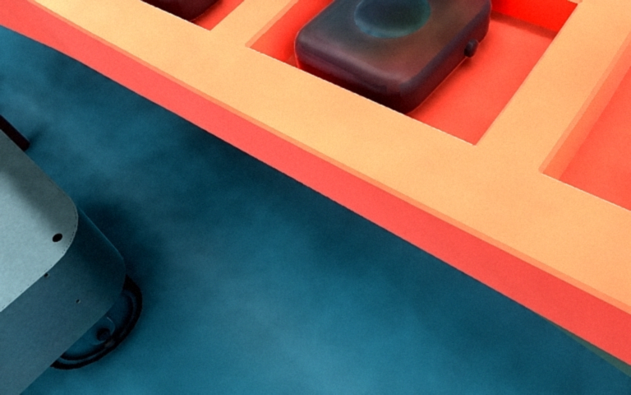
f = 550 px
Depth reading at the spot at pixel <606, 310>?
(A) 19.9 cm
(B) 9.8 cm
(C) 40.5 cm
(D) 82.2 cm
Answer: (B)
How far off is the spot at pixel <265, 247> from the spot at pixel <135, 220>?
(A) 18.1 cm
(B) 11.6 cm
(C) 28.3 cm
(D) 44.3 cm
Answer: (C)
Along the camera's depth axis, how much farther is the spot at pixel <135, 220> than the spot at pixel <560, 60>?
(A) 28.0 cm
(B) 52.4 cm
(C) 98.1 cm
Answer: (C)
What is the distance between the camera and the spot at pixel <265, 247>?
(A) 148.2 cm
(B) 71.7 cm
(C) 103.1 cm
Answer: (C)
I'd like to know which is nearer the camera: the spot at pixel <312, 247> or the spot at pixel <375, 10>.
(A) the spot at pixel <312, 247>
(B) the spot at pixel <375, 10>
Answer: (B)
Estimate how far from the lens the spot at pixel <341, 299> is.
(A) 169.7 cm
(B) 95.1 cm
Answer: (B)
